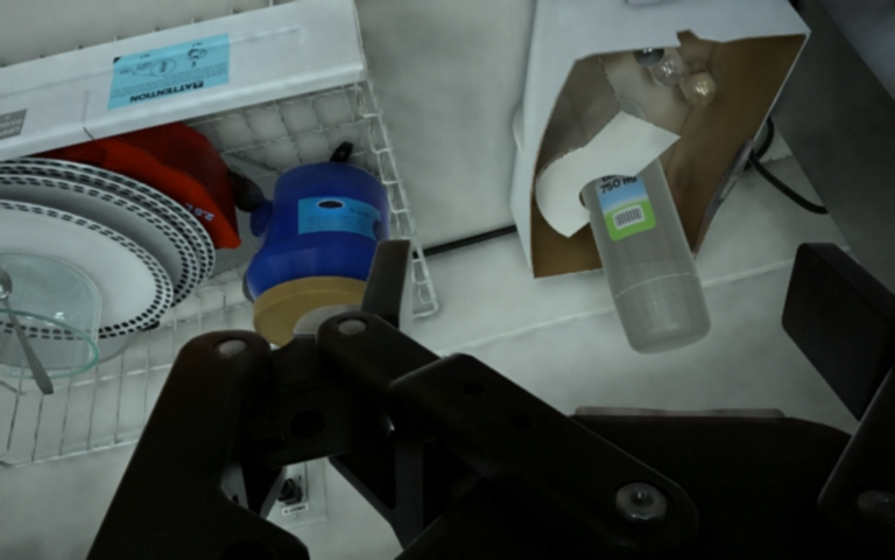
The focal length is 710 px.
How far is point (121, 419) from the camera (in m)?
0.937
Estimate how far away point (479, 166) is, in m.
0.839
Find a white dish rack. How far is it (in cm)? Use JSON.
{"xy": [115, 93], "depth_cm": 54.6}
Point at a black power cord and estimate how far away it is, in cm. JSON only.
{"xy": [798, 198], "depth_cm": 74.6}
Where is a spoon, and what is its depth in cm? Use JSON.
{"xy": [35, 362], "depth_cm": 74.6}
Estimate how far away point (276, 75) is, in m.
0.534
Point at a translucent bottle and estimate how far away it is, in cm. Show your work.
Pixel: (650, 229)
Endpoints: (604, 274), (688, 245)
Span in the image = √((688 − 604)² + (274 − 245)²) = 89 px
True span ≈ 8.9 cm
Depth = focal length × true span / span in the image = 710 × 8.9 / 89 = 71.0 cm
